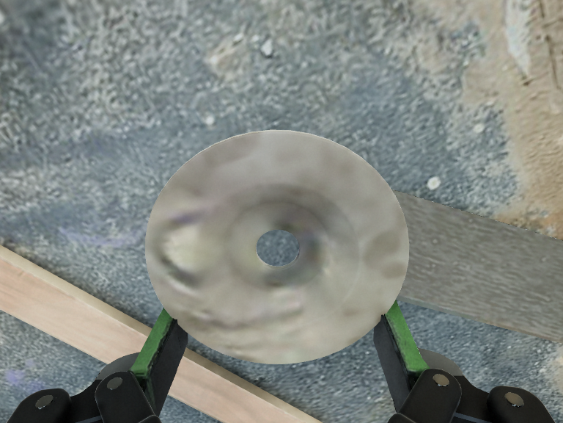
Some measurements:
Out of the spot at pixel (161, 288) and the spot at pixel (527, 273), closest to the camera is the spot at pixel (161, 288).
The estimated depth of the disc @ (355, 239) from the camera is 12.5 centimeters.
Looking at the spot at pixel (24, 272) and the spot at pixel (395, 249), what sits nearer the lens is the spot at pixel (395, 249).
